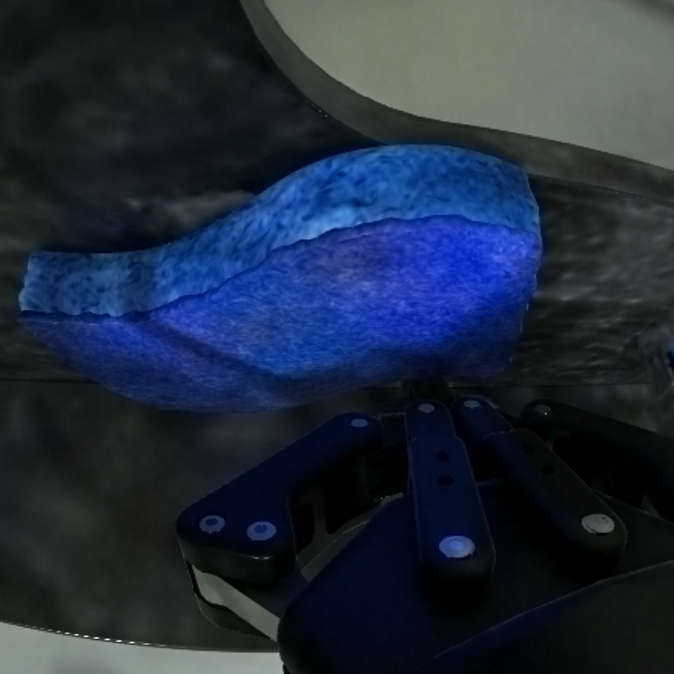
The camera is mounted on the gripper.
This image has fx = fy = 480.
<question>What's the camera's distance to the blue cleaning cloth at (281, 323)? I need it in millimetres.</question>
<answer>93 millimetres.</answer>
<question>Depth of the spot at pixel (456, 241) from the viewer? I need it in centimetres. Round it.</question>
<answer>Looks like 7 centimetres.</answer>
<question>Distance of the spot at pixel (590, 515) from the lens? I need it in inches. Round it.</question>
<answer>Approximately 3 inches.</answer>
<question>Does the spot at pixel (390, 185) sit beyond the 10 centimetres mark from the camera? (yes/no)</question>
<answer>no</answer>
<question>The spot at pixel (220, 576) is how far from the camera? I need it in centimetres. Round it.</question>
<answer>It's 8 centimetres away.</answer>
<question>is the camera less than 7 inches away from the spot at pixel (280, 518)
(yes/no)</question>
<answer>yes</answer>
